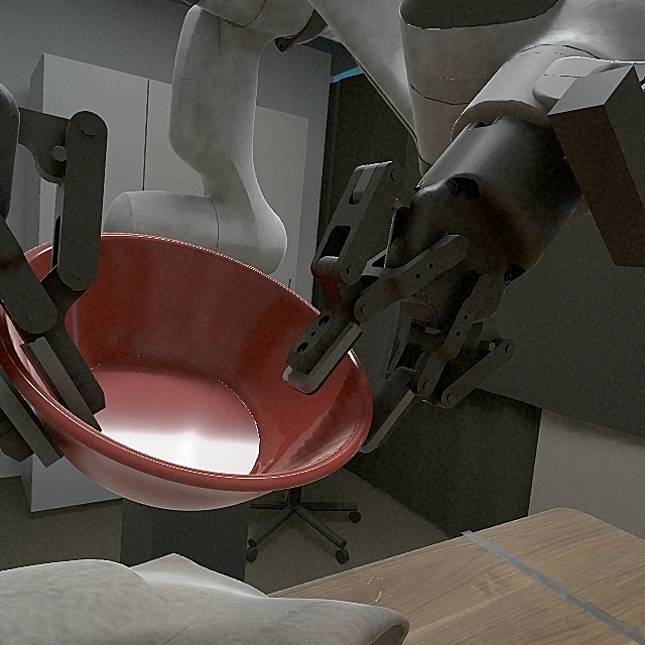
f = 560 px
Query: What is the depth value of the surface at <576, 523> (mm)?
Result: 773 millimeters
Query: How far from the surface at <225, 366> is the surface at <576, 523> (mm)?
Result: 671 millimeters
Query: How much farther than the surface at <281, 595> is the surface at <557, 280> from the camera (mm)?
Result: 1437 millimeters
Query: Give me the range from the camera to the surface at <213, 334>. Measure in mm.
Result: 306 millimeters
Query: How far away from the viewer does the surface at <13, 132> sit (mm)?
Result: 176 millimeters
